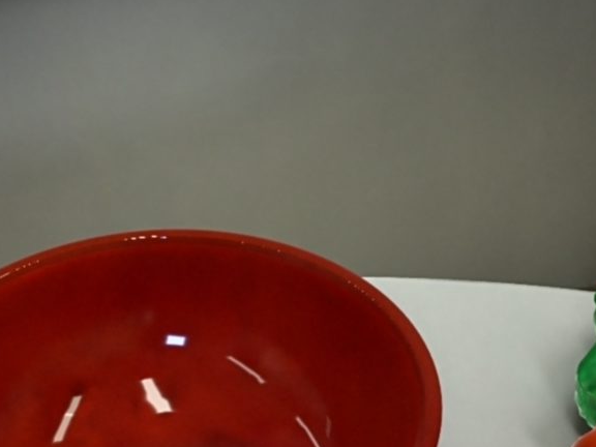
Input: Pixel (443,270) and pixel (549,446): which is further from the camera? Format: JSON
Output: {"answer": "pixel (443,270)"}
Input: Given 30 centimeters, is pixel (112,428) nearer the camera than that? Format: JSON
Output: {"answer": false}
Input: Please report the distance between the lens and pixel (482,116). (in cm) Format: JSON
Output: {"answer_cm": 144.8}
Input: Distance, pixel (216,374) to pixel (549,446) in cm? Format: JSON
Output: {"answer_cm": 10.8}
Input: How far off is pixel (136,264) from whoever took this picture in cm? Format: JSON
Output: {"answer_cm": 52.1}
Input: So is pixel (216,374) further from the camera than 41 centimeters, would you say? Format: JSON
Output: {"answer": true}
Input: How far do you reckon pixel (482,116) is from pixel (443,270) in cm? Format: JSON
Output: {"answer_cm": 16.6}
